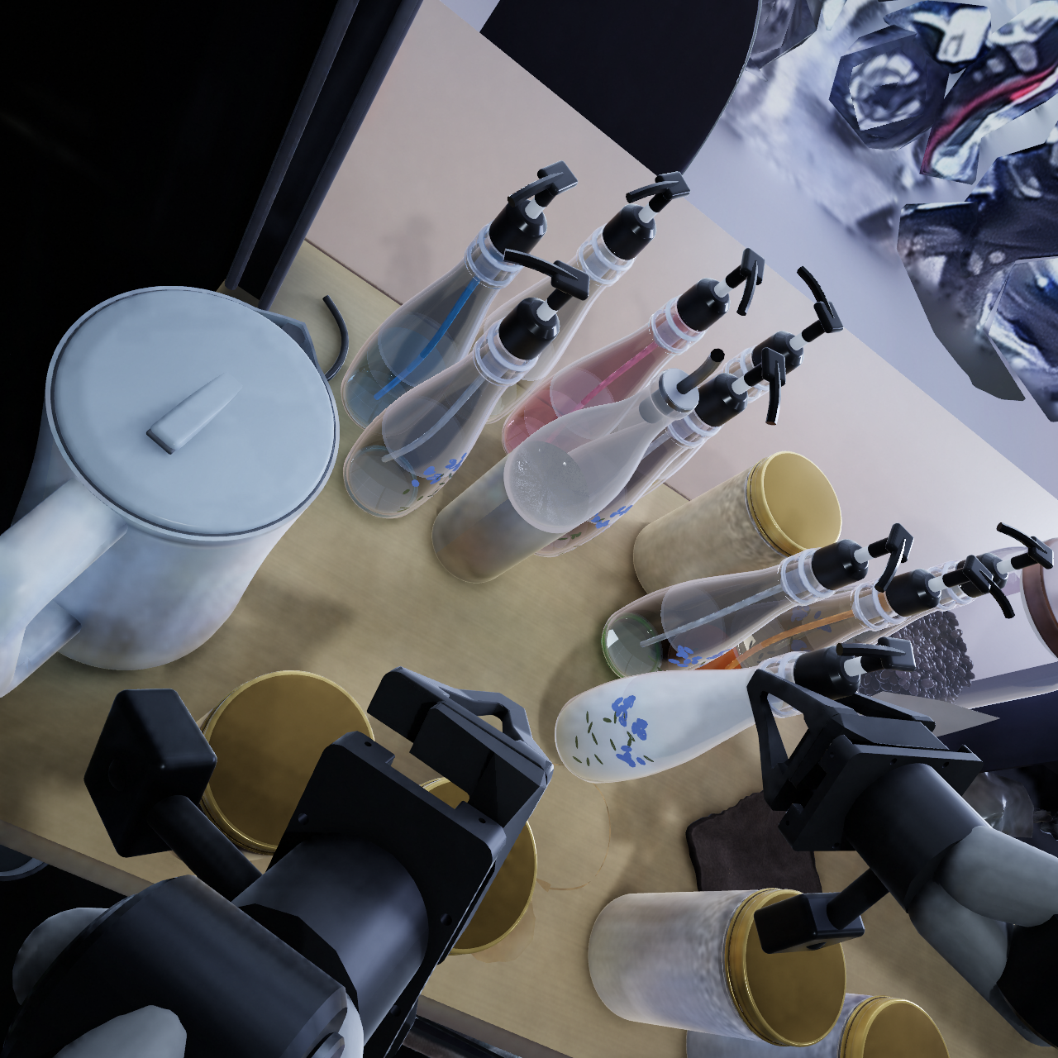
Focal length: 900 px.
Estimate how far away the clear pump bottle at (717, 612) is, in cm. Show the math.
Actual size ≈ 5.8 cm
Edge pixels: (706, 577), (730, 649)
Apparent size = sqrt((730 - 706)^2 + (649 - 577)^2) = 76 px
Distance = focal length * actual size / apparent size = 900 * 5.8 / 76 = 68.7 cm
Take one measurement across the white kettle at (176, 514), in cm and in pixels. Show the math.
Actual size ≈ 12.3 cm
Edge pixels: (29, 472), (276, 543)
Apparent size = sqrt((276 - 29)^2 + (543 - 472)^2) = 257 px
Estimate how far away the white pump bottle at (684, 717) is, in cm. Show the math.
Actual size ≈ 5.9 cm
Edge pixels: (675, 670), (693, 758)
Apparent size = sqrt((693 - 675)^2 + (758 - 670)^2) = 90 px
Distance = focal length * actual size / apparent size = 900 * 5.9 / 90 = 59.0 cm
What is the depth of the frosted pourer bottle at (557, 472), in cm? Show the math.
Actual size ≈ 6.9 cm
Edge pixels: (531, 434), (589, 518)
Apparent size = sqrt((589 - 531)^2 + (518 - 434)^2) = 102 px
Distance = focal length * actual size / apparent size = 900 * 6.9 / 102 = 60.9 cm
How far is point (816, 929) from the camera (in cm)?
46.6
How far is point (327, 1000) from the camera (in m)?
0.192
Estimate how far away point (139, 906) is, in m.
0.190
